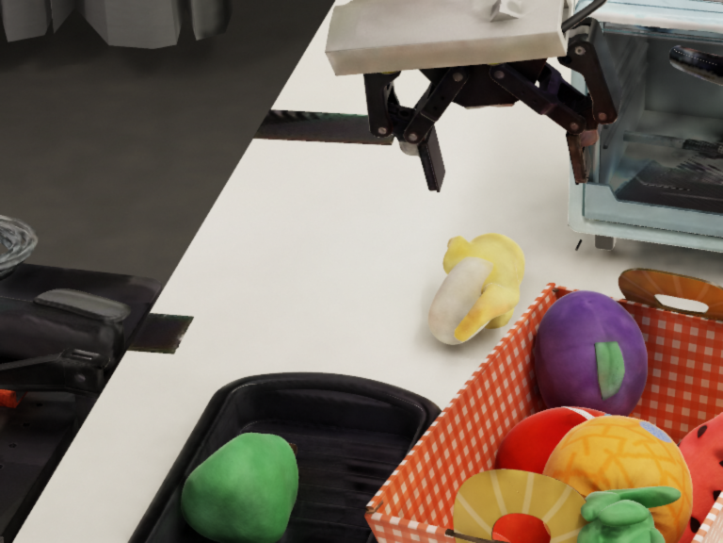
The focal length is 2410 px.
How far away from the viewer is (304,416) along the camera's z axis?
1571 millimetres

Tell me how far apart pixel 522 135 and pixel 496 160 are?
4.8cm

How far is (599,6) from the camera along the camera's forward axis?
129.9cm

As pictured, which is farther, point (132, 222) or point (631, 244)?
point (132, 222)

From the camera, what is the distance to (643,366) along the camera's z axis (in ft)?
4.85

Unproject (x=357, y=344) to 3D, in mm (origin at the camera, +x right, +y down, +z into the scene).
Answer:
(-3, 50, 1662)

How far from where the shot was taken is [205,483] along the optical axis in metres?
1.44

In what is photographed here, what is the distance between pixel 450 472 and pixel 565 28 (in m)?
0.28

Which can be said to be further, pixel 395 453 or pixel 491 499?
pixel 395 453

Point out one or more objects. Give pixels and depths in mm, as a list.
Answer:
- green plush pear (236, 487): 1427 mm
- purple plush eggplant (596, 338): 1461 mm
- banana (497, 258): 1663 mm

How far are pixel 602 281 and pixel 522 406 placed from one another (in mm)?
262

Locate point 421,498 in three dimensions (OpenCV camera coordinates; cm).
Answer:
(3.4, 12.9, 137.3)

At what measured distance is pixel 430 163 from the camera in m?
1.47

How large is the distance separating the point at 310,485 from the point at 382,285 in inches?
10.11

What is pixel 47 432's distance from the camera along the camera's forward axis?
1661 mm

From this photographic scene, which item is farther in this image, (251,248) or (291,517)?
(251,248)

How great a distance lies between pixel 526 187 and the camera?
1849 mm

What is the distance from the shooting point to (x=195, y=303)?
171.7 centimetres
